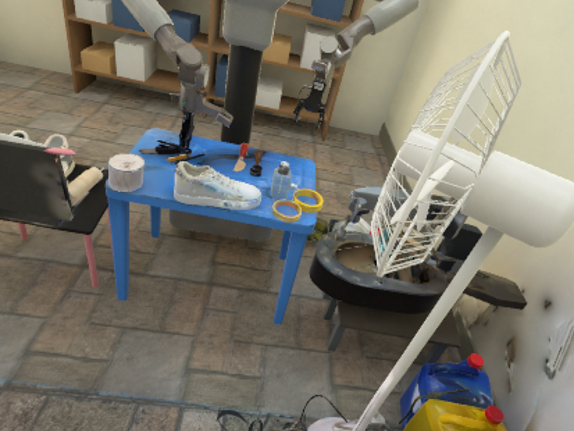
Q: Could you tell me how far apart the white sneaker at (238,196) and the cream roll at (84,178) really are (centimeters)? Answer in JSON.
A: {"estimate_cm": 61}
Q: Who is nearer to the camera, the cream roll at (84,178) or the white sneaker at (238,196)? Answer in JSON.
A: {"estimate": "white sneaker"}
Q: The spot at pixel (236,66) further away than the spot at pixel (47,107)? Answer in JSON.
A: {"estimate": false}
